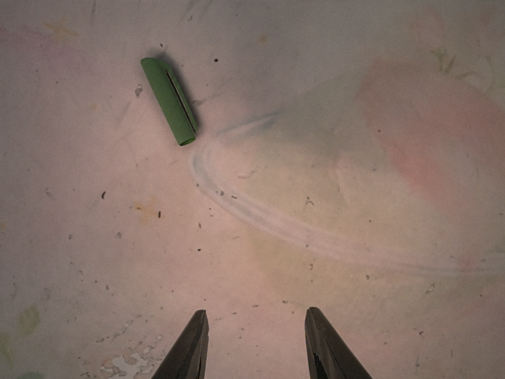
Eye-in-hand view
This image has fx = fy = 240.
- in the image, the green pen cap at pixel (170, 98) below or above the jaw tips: above
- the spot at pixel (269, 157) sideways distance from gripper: 10 mm right
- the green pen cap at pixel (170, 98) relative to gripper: 54 mm left, 72 mm up, 104 mm forward
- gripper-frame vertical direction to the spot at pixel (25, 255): down
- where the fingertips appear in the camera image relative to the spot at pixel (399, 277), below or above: below
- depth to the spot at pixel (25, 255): 184 mm
